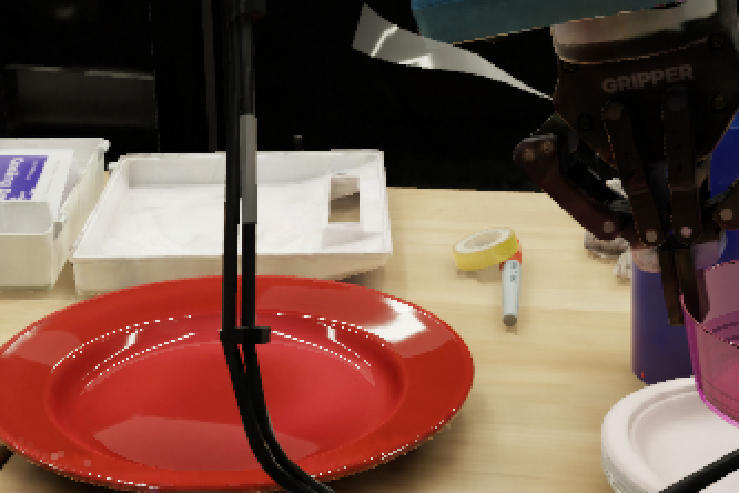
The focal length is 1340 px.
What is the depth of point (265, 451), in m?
0.418
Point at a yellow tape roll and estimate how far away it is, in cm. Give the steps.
Position in the image: (491, 240)
Edge pixels: (455, 258), (516, 238)
Apparent span = √((516 − 455)² + (258 − 238)²) = 64 px
True span ≈ 4.2 cm
Depth = focal length × true span / apparent span = 1340 × 4.2 / 64 = 87.9 cm
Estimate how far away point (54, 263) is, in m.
0.885
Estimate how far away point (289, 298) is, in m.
0.802
